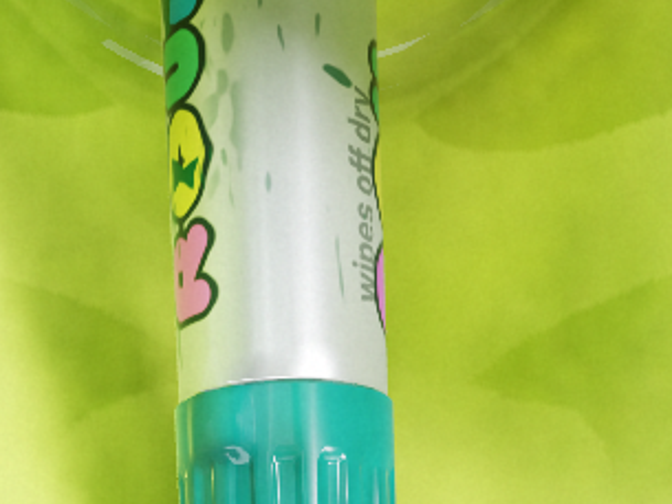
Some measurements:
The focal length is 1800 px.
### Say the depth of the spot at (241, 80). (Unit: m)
Roughly 0.140 m

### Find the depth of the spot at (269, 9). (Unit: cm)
Roughly 14.2 cm

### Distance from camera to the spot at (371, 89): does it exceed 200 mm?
No

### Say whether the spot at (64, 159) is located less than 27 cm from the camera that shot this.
Yes

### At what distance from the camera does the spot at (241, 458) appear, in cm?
Roughly 13.2 cm

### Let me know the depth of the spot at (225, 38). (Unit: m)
Roughly 0.142 m

